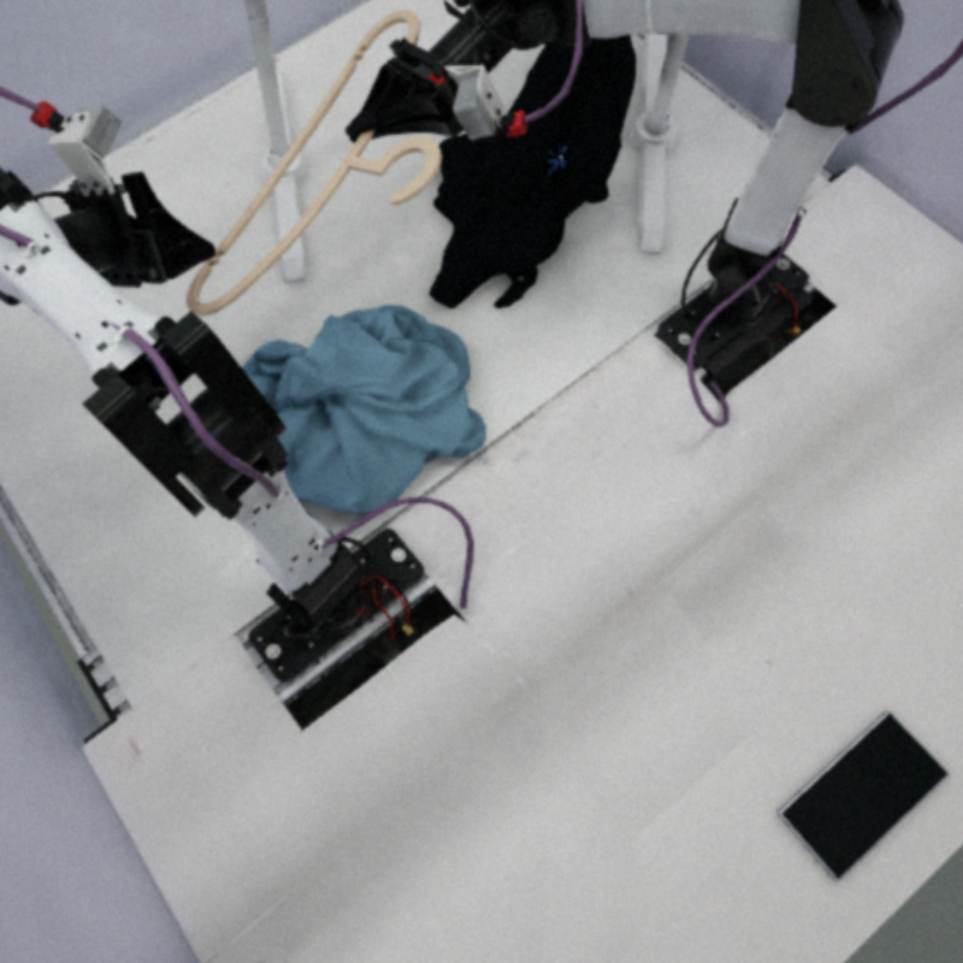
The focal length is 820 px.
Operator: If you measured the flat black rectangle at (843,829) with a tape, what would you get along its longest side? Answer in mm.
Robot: 158 millimetres.
